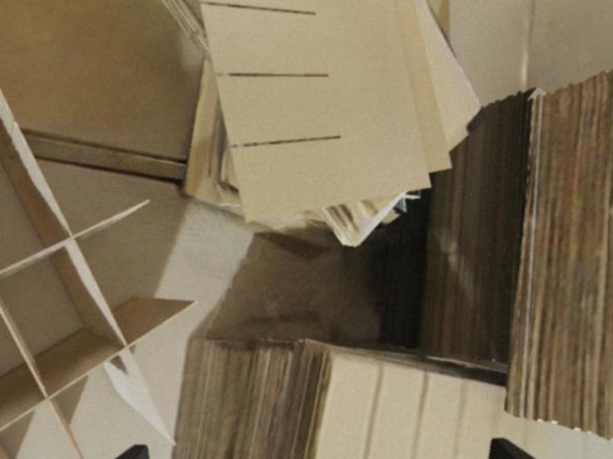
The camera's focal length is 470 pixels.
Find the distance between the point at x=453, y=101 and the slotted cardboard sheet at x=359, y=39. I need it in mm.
128 mm

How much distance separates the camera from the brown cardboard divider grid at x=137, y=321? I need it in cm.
37.2 cm

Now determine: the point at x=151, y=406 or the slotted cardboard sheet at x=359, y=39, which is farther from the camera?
the slotted cardboard sheet at x=359, y=39

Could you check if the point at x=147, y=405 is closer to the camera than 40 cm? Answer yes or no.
yes

